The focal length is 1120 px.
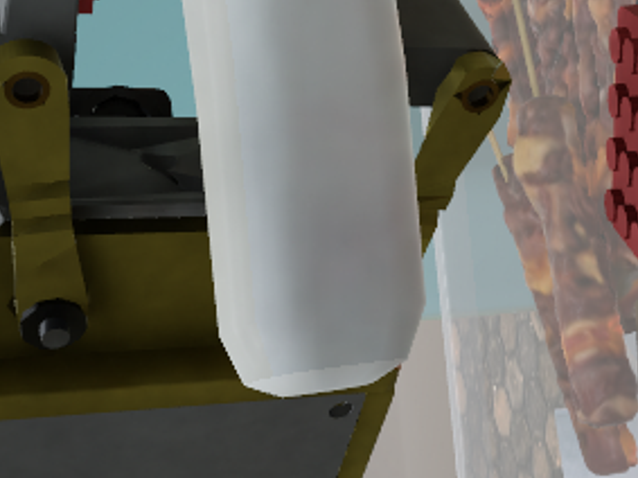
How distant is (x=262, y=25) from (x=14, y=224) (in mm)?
66

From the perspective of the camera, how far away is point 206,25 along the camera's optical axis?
116mm

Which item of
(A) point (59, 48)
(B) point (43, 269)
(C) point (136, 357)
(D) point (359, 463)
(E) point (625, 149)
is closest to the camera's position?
(E) point (625, 149)

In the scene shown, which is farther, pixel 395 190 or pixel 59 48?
pixel 59 48

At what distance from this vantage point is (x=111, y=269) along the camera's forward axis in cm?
17.8

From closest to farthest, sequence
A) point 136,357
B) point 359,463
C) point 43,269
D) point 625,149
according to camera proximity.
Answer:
point 625,149 → point 43,269 → point 136,357 → point 359,463

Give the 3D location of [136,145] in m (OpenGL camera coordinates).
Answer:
(-0.030, 0.016, -0.185)

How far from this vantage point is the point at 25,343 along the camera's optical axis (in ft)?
0.603

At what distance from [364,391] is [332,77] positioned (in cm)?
10.3

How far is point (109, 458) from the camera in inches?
7.77

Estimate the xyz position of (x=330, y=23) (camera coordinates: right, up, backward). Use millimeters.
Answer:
(1, 22, -112)

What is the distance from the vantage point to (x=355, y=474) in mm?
222

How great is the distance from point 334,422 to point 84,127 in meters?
0.071

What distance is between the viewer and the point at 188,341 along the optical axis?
0.194 m

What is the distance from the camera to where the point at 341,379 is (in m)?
0.111

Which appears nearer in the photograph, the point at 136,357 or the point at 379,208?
the point at 379,208

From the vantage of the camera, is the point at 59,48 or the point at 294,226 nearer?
the point at 294,226

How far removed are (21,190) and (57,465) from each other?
60 mm

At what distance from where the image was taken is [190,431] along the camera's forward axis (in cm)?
19.8

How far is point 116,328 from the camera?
0.614 feet

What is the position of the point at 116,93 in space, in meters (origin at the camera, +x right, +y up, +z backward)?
(-0.039, 0.028, -0.215)

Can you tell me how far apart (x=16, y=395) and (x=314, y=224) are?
9.1cm
